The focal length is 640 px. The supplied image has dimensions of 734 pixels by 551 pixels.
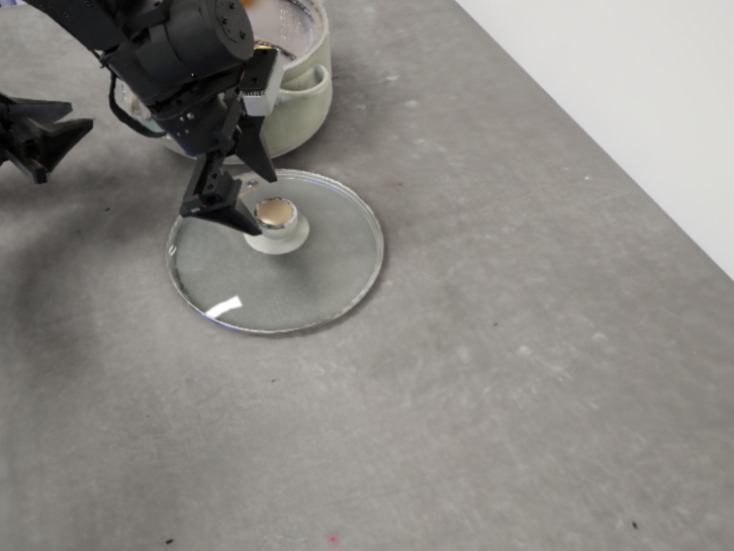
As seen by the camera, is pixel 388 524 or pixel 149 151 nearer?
pixel 388 524

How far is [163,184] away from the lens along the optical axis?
76.2 centimetres

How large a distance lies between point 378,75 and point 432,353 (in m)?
0.469

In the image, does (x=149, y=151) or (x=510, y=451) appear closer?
(x=510, y=451)

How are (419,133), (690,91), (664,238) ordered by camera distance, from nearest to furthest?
1. (690,91)
2. (664,238)
3. (419,133)

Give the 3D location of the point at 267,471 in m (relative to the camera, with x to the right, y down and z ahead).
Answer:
(-0.086, 0.170, 0.554)

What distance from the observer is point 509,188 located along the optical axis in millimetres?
791

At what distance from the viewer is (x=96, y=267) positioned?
2.232 ft

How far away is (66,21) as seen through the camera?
18.82 inches

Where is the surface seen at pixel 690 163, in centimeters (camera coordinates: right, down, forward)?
(37.2, -12.9, 73.1)

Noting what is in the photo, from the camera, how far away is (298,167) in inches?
31.24

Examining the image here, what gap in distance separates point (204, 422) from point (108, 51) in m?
0.330

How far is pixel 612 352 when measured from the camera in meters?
0.650

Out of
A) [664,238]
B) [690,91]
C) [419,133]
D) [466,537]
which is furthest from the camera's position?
[419,133]

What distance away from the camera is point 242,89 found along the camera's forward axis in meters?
0.521

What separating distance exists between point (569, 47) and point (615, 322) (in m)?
0.400

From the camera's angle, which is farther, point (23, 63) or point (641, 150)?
point (23, 63)

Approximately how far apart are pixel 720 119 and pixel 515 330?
1.037ft

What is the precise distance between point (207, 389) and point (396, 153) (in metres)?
0.393

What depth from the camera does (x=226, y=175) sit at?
0.557 meters

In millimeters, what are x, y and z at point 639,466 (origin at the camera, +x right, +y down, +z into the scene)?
(246, 173, 576)

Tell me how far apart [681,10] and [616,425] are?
44.4 centimetres

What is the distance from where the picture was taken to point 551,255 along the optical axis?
72.7cm
